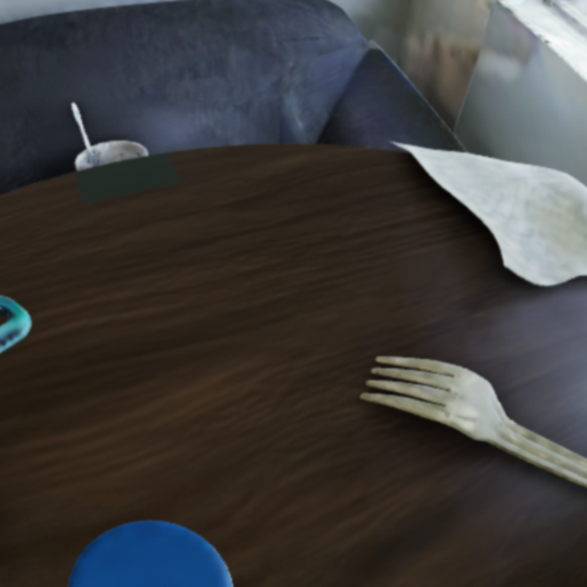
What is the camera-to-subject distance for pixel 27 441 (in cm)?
18.0

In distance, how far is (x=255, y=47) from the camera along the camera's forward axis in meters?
1.043

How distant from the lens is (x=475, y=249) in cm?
27.4

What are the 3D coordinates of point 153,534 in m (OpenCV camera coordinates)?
(-0.024, 0.043, 0.094)

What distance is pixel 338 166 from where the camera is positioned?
0.298 metres

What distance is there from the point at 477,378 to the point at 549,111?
998 millimetres

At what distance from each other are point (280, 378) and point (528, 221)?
16.8 cm

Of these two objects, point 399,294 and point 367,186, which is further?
point 367,186

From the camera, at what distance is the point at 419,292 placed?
25.1 cm

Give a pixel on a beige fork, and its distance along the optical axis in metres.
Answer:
[481, 416], 0.200 metres

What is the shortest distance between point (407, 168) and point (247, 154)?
0.287 feet

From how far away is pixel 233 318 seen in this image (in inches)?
8.94

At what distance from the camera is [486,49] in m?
1.167

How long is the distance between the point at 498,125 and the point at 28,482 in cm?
123.5

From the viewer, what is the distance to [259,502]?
0.182 metres

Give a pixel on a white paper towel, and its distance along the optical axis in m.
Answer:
(510,195), 0.296 m

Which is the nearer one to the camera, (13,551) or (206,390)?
(13,551)

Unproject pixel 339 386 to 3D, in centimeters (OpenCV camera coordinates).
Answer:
(1.8, 3.5, 21.5)
